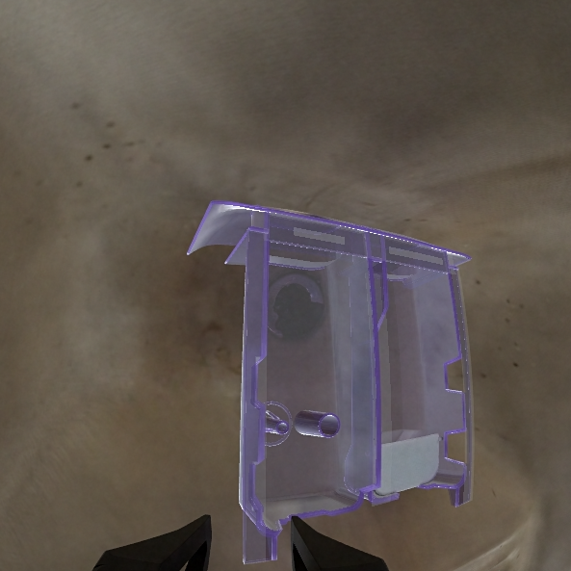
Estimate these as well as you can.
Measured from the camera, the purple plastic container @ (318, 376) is 25 centimetres away.
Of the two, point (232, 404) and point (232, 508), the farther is point (232, 404).
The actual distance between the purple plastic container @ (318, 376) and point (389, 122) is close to 18 centimetres.
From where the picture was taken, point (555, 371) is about 27 centimetres away.
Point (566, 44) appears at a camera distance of 6 centimetres.
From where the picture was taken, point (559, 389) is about 26 centimetres away.
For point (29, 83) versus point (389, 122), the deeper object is point (389, 122).
